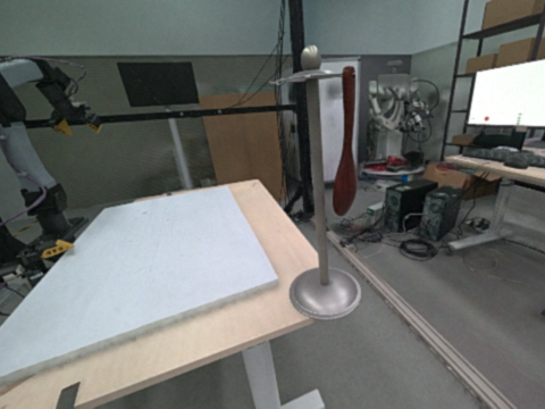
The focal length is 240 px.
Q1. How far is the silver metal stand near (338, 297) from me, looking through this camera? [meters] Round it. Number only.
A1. 0.44

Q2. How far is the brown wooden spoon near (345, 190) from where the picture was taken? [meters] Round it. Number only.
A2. 0.34

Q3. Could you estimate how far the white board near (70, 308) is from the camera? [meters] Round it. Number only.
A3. 0.53

